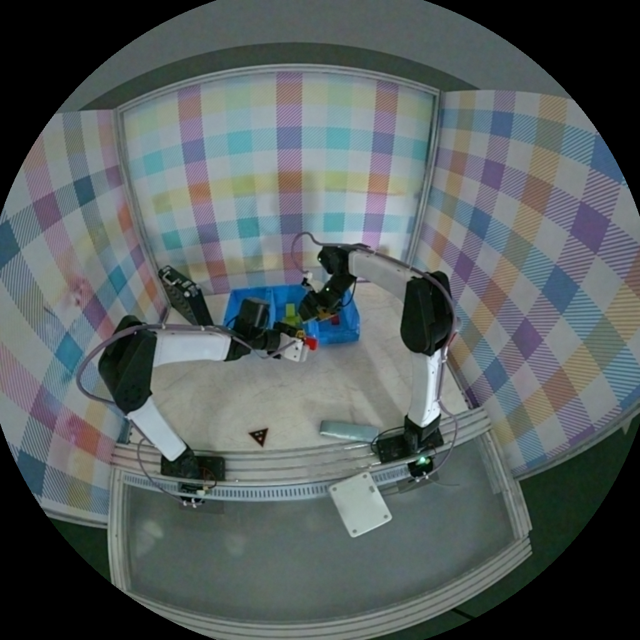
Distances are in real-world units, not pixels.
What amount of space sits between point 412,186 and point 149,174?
1062 mm

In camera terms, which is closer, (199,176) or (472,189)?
(472,189)

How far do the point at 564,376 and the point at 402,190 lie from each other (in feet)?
2.874

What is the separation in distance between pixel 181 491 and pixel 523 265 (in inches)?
43.52

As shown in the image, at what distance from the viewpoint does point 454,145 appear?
57.3cm

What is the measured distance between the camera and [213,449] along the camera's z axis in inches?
20.75

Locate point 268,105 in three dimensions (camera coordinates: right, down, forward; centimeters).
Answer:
(-17.4, -72.3, 52.9)

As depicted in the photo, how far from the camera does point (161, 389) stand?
0.642m

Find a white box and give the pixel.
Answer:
(346,494)

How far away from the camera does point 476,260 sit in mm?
631

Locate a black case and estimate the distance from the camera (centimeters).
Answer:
[177,288], 69.9 centimeters

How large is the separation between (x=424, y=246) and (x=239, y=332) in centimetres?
86.1

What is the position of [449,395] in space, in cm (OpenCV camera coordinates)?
(43.0, 25.1, 66.3)

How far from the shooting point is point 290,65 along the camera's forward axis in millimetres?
411

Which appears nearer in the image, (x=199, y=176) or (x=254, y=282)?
(x=199, y=176)

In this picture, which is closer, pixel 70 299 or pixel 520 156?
pixel 520 156

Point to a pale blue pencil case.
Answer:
[327, 427]

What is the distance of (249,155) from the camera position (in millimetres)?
650

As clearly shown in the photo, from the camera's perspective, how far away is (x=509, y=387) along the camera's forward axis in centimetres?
51.3

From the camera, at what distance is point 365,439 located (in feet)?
1.811
